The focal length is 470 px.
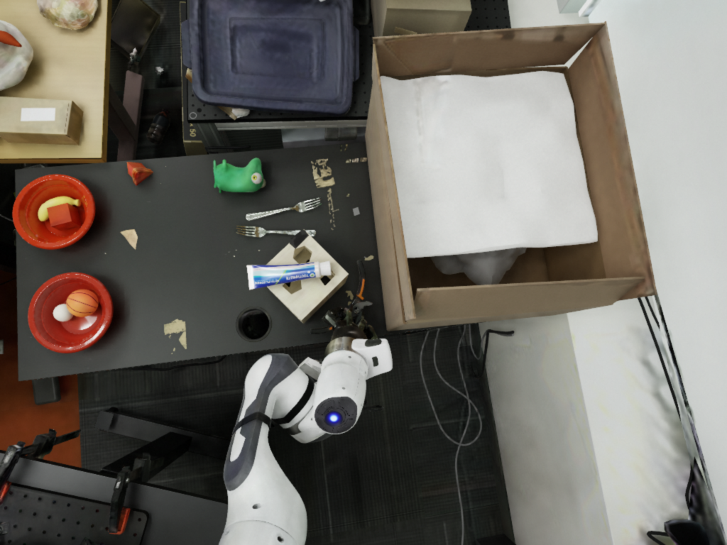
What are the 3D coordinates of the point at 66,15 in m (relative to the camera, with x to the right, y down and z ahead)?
(-0.723, -0.626, 1.149)

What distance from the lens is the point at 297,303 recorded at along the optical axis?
99.6 centimetres

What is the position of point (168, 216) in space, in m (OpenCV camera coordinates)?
(-0.471, -0.137, 1.142)

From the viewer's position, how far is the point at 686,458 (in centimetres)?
114.3

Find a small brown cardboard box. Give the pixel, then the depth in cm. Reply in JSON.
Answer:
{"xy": [58, 123], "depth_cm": 108.5}

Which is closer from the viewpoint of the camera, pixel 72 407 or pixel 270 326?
pixel 270 326

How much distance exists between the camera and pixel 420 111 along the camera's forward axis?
0.95 m

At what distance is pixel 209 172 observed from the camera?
1169mm

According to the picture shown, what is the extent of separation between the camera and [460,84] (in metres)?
0.97

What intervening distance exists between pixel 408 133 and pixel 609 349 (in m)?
0.74

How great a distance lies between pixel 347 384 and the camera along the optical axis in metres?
0.78

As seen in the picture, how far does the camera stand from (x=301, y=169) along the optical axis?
3.910 ft

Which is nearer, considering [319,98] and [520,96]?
[520,96]

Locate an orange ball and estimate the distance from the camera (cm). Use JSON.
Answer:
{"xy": [77, 307], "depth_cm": 102.9}

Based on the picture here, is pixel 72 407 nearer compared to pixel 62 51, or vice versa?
pixel 62 51

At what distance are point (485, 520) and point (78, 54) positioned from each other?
2.00 m

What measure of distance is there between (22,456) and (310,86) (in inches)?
37.31

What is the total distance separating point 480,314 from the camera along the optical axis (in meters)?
0.89

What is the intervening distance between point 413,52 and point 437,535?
1678mm
